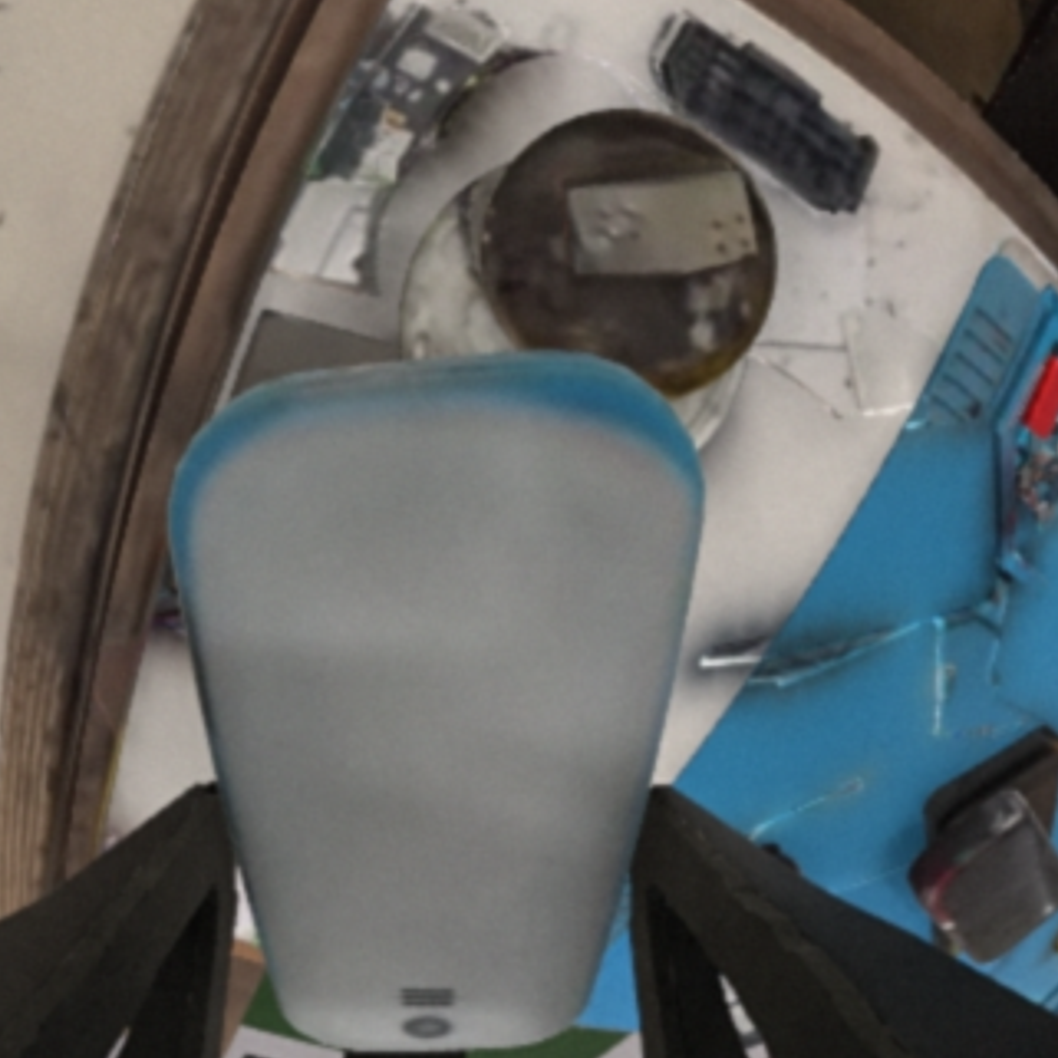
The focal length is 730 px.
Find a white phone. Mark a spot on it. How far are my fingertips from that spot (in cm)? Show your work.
Where the fingertips would meet: pixel (434, 824), depth ≈ 9.7 cm
White phone: pixel (509, 594), depth ≈ 7.1 cm
Forward = object depth - fingertip depth = 7.1 - 9.7 = -2.6 cm
Right of the fingertips ≈ 0.7 cm
Down from the fingertips ≈ -3.0 cm
Straight-line distance = √(forward² + right² + down²) = √((-2.6)² + 0.7² + (-3.0)²) = 4.0 cm
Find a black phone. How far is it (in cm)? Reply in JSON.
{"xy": [1039, 769], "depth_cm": 20.8}
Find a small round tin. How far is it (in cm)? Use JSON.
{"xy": [683, 291], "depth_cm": 12.2}
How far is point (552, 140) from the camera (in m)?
0.108
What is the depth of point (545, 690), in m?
0.077
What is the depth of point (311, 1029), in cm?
11.5
